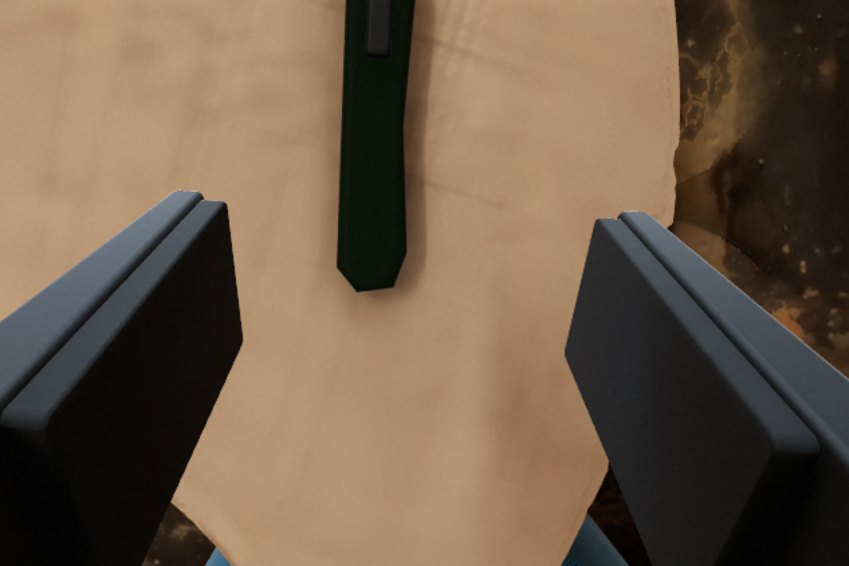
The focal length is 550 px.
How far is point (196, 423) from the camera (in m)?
0.062
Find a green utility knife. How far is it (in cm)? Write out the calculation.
Location: (381, 46)
Endpoints: (340, 144), (403, 146)
Size in pixels = √((403 − 340)² + (146 − 144)²) = 63 px
Real size ≈ 2.0 cm
Depth = focal length × real size / size in pixels = 550 × 2.0 / 63 = 17.5 cm
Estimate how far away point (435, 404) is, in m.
0.198
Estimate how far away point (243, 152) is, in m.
0.187
